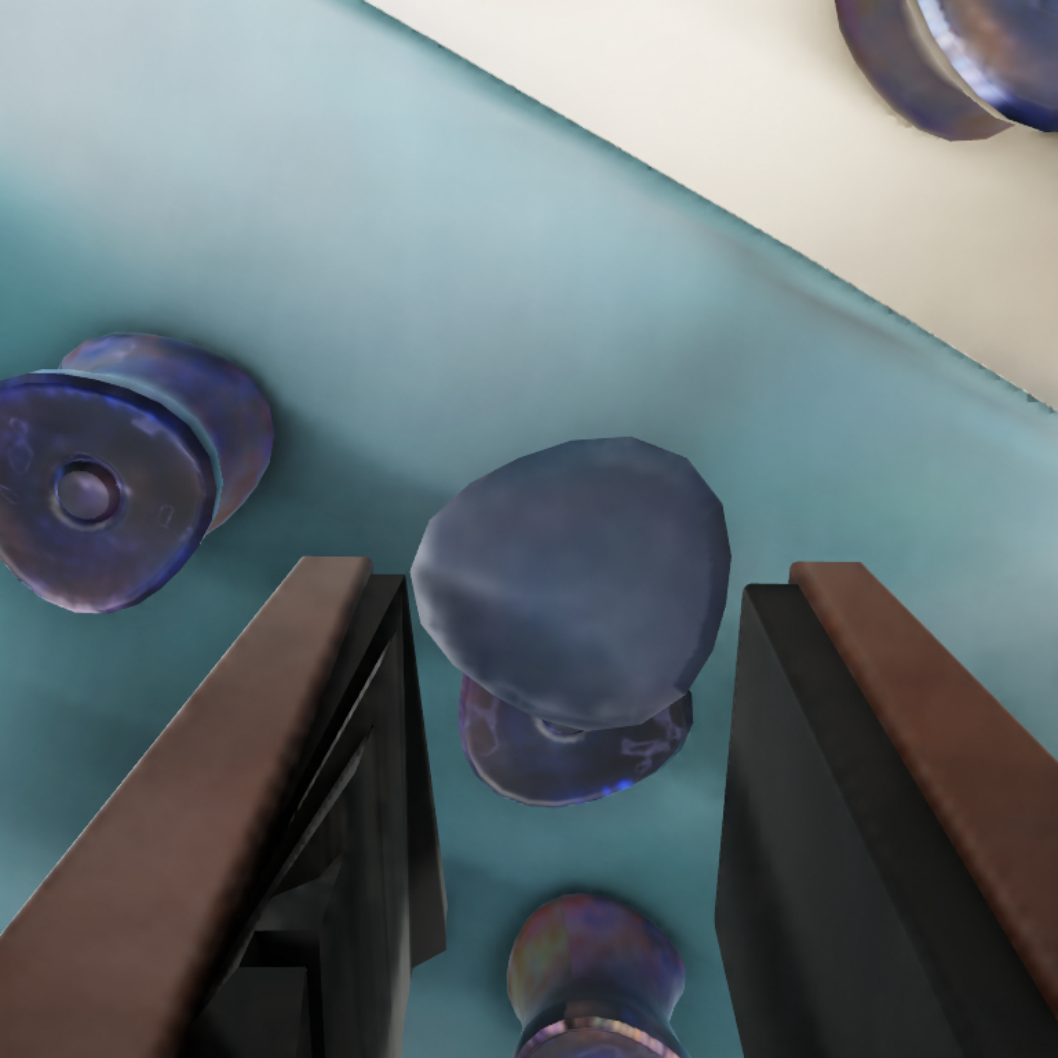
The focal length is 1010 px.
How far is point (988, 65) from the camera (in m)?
0.075
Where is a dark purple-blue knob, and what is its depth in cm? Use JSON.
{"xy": [84, 459], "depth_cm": 9.1}
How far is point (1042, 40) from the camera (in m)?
0.074
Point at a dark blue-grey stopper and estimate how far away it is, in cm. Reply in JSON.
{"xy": [595, 555], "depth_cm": 6.1}
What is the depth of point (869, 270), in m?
0.100
